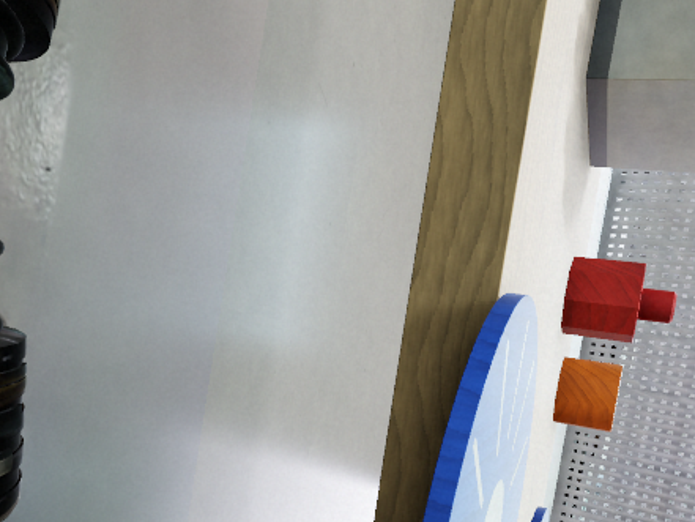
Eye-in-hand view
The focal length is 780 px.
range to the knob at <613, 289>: 29.4 centimeters
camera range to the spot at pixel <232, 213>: 162.3 centimeters
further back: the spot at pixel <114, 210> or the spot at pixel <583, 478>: the spot at pixel <114, 210>
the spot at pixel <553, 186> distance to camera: 21.5 centimeters
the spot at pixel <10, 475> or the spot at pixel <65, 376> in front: the spot at pixel <10, 475>
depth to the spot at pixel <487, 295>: 15.6 centimeters
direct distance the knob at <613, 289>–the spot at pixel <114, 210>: 107.2 centimeters
